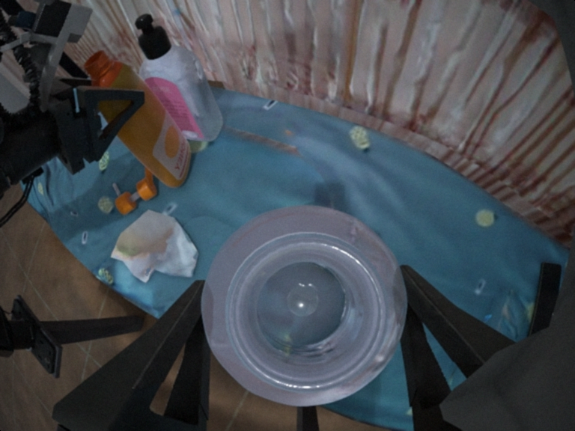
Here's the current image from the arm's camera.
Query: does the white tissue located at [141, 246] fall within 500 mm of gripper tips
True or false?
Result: true
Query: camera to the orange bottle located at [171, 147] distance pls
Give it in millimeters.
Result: 288
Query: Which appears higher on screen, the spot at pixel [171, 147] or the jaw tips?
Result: the spot at pixel [171, 147]
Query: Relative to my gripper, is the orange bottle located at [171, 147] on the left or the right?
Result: left
